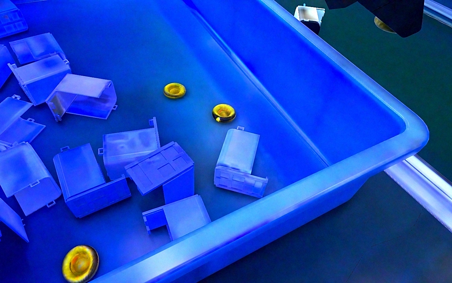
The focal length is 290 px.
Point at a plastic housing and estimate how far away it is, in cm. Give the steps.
Pixel: (164, 159)
Edge pixels: (139, 191), (194, 162)
Span in pixels = √((194 - 139)² + (191 - 162)²) = 62 px
True span ≈ 3.9 cm
Distance = focal length × true span / span in pixels = 290 × 3.9 / 62 = 18.2 cm
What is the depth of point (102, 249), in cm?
18.9
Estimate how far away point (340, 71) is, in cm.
20.2
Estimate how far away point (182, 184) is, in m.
0.194
